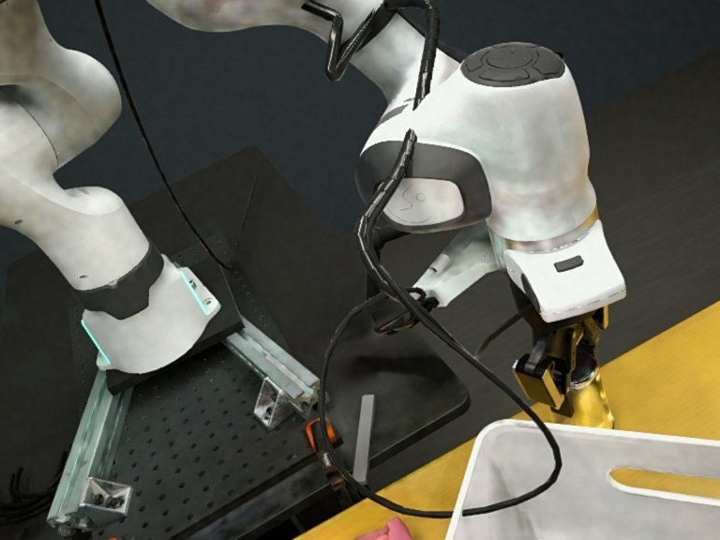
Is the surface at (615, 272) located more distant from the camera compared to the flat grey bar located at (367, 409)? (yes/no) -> No
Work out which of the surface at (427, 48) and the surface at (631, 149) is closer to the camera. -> The surface at (427, 48)
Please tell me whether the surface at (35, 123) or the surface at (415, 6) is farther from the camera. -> The surface at (35, 123)
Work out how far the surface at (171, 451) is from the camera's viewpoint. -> Approx. 86.0 cm
